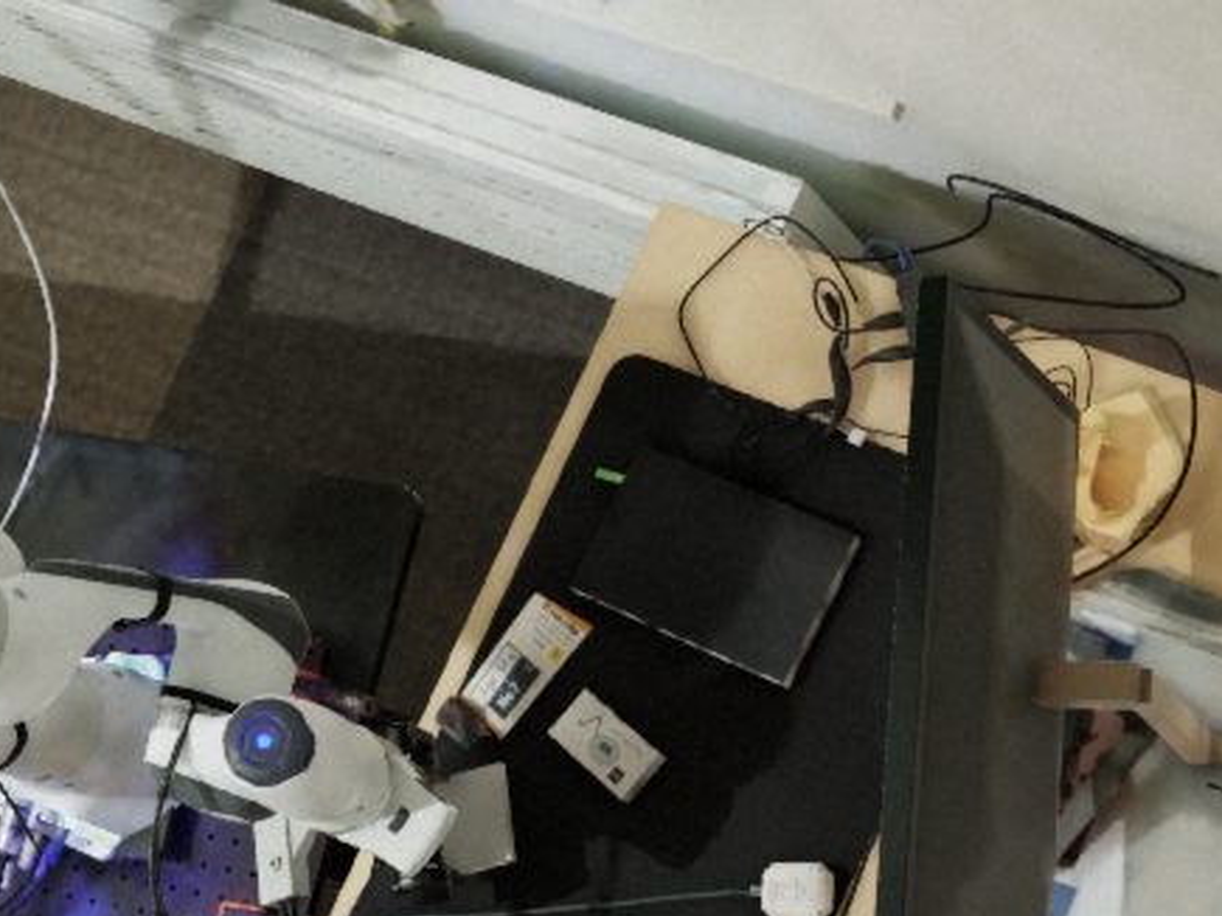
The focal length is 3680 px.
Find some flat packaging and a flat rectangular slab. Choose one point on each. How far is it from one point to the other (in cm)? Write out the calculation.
Flat packaging: pixel (523, 642), depth ≈ 315.9 cm
Flat rectangular slab: pixel (765, 560), depth ≈ 307.8 cm
Gap in the image plane ≈ 21.5 cm
Depth gap = 315.9 − 307.8 = 8.1 cm
Total distance = √(gap in the image plane² + depth gap²) = √(21.5² + 8.1²) = 23.0 cm
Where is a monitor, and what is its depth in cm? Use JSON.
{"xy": [970, 583], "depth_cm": 262.0}
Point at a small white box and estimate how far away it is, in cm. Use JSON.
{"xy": [611, 760], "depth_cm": 308.3}
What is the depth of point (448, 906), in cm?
312.2
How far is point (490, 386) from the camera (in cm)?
412.3
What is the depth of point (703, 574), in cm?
309.6
